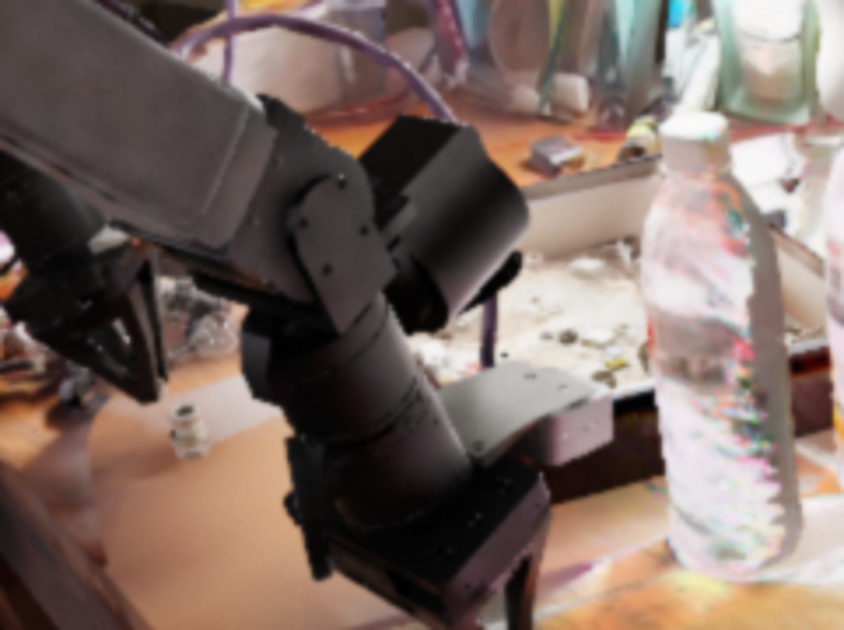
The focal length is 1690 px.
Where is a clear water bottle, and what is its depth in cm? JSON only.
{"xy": [740, 313], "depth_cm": 76.6}
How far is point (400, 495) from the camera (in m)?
0.67
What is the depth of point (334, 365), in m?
0.63
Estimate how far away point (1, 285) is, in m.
1.33
